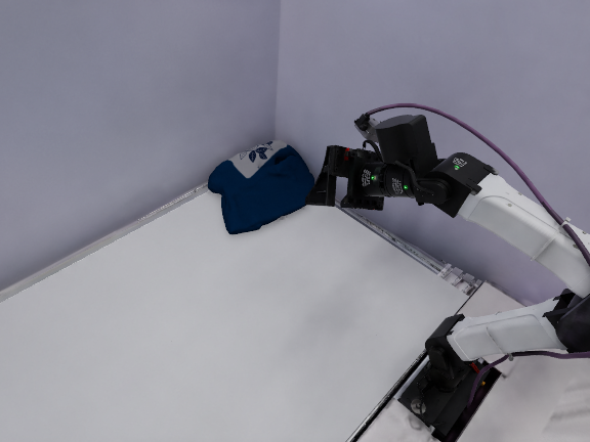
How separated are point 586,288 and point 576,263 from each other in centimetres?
3.2

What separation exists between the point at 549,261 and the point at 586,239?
47 mm

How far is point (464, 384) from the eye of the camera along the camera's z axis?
0.844m

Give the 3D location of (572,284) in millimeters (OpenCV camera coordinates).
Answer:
(340, 78, 529)

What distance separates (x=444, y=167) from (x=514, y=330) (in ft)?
0.882

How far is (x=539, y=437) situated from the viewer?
781 mm

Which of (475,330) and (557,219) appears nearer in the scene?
(557,219)

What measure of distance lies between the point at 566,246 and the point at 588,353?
0.418ft

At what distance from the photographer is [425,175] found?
59.6 centimetres

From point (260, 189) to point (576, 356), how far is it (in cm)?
82.1

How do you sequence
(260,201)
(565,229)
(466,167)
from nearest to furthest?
1. (565,229)
2. (466,167)
3. (260,201)

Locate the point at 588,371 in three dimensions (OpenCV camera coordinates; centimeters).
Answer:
(60.0, 30.9, 88.1)

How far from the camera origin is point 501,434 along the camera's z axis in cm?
78.0

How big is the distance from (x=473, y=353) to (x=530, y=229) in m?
0.271

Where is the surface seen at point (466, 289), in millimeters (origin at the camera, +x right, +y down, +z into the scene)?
(419, 166, 1046)

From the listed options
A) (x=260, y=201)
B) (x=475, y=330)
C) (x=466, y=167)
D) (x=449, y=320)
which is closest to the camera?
(x=466, y=167)

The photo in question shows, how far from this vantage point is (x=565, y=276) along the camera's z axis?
0.532m

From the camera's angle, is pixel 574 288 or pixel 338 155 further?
pixel 338 155

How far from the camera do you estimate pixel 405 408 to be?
805 millimetres

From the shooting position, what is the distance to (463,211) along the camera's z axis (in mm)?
584

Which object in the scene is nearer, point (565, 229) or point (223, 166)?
point (565, 229)

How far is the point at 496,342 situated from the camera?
666 mm

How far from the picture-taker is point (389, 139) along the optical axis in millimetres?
617
